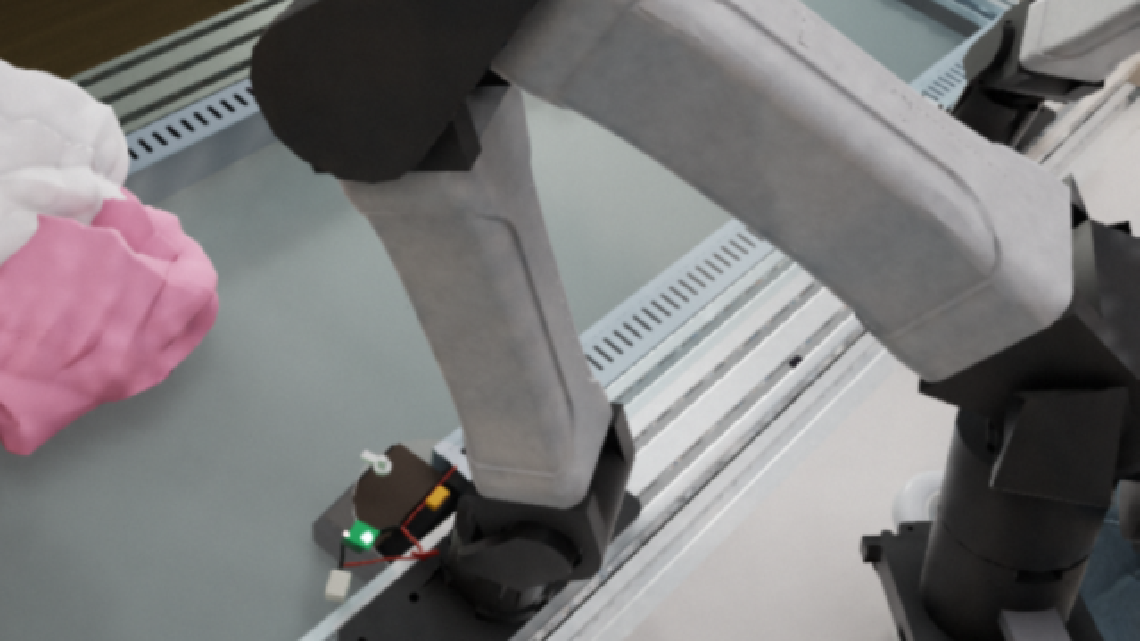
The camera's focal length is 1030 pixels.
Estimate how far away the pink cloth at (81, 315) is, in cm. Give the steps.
Actual size: about 12.1 cm
Endpoints: (35, 231), (126, 398)
Size in pixels = sqrt((126 - 35)^2 + (398 - 231)^2) = 190 px
Distance = focal length * actual size / size in pixels = 1030 * 12.1 / 190 = 65.6 cm
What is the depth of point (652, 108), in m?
0.307
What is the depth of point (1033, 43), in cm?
76.4
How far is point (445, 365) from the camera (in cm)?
44.1
